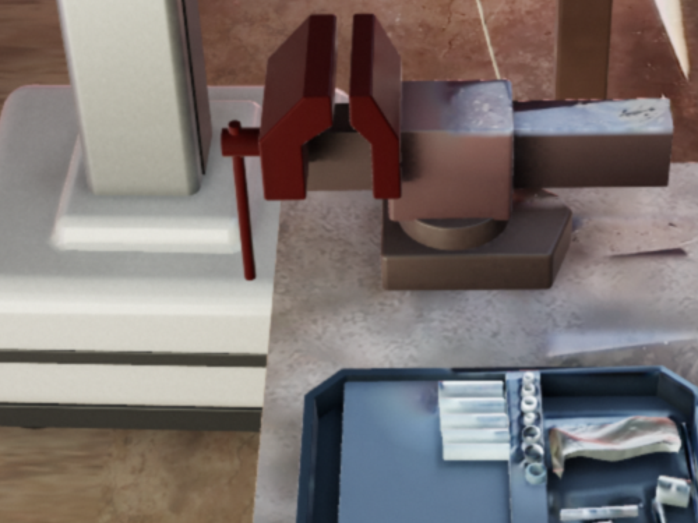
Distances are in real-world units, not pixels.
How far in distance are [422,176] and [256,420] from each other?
0.83m

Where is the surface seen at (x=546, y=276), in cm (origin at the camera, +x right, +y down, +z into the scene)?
(21.4, 1.7, 209.3)

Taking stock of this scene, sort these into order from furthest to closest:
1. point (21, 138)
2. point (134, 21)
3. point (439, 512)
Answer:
point (21, 138)
point (134, 21)
point (439, 512)

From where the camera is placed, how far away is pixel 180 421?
2784mm

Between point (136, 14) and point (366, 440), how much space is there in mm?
823

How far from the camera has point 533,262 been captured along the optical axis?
6.824 feet

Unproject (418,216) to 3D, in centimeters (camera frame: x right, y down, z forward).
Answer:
(7.4, -4.8, 207.7)

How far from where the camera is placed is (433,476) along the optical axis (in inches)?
73.40

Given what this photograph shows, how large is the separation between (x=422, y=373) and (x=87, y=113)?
2.758 feet

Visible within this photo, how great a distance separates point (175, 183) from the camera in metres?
2.68

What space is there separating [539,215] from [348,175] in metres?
0.22

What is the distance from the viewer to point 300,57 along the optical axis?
2000mm

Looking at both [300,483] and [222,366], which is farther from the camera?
[222,366]

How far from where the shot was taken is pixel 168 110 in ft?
8.51

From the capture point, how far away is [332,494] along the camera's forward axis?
6.177ft

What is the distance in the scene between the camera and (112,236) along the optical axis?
8.758 feet

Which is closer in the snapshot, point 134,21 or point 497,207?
point 497,207
